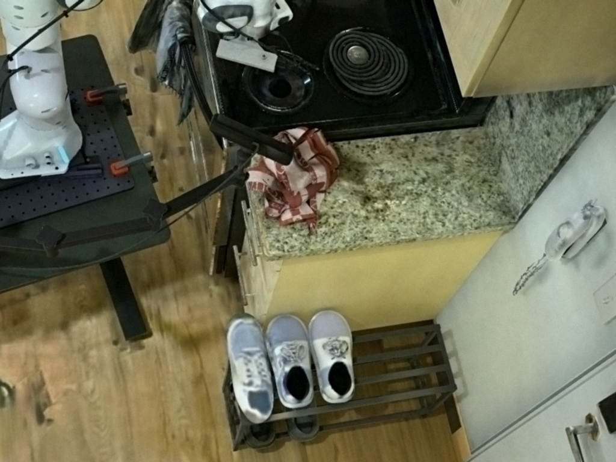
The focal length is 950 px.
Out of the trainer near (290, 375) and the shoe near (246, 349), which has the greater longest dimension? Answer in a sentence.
Between the trainer near (290, 375) and the shoe near (246, 349), the physically larger object is the shoe.
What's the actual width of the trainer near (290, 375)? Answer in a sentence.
From the image, the width of the trainer near (290, 375) is estimated at 0.4 ft.
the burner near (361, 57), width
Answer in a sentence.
The burner near (361, 57) measures 0.5 ft across.
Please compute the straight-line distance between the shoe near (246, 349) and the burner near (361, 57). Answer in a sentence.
The actual distance between the shoe near (246, 349) and the burner near (361, 57) is close to 2.8 ft.
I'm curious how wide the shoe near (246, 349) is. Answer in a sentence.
For the shoe near (246, 349), the width is 0.3 ft.
